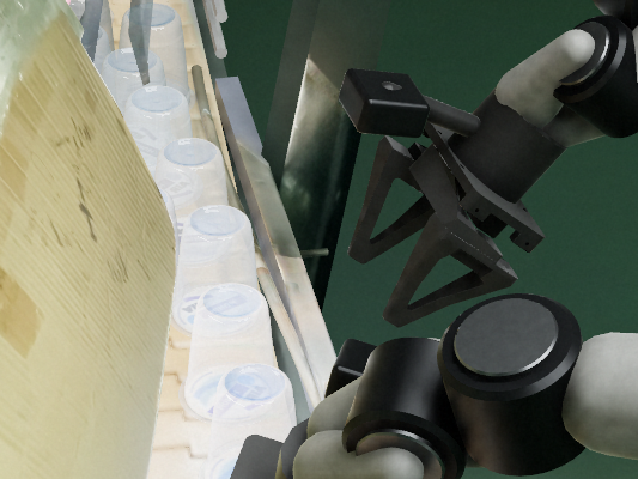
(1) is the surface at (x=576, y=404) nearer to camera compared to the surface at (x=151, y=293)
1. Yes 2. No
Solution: 1
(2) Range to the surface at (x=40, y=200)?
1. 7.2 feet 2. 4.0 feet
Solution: 2
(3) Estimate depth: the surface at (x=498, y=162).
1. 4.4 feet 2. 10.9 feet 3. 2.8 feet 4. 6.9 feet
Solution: 1
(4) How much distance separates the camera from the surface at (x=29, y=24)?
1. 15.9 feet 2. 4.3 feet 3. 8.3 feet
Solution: 2
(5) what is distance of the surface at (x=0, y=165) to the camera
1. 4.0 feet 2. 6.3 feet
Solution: 1
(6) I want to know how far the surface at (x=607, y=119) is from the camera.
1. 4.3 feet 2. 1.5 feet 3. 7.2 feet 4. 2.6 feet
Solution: 1
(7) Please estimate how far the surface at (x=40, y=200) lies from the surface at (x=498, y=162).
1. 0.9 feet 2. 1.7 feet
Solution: 1
